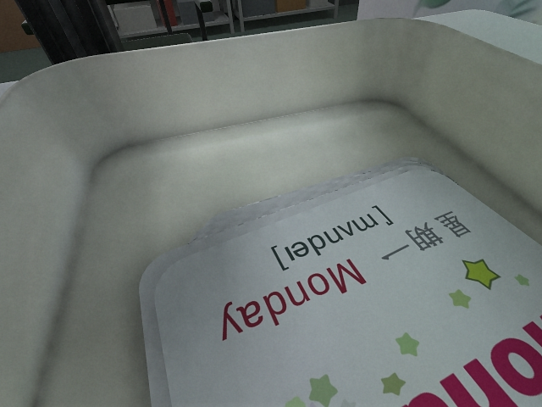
**Question:** Would you say the surface at (157, 136) is behind the surface at (144, 309), depth-wise, from the camera's view? Answer in JSON.
**Answer:** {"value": true}

**Question:** Please tell me the depth of the surface at (282, 298) as seen from the camera. (Unit: mm) Answer in JSON.
**Answer:** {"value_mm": 69}

**Question:** Quick one: depth of the surface at (327, 174)? (Unit: mm) Answer in JSON.
**Answer:** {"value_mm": 122}

